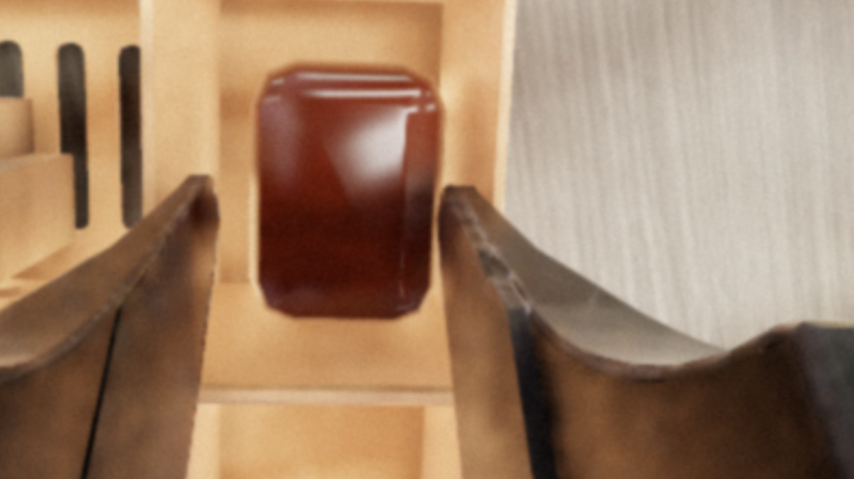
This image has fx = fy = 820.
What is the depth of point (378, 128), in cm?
15.2
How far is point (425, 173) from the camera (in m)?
0.155
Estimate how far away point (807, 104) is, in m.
0.235
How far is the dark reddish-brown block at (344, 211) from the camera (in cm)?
15.7
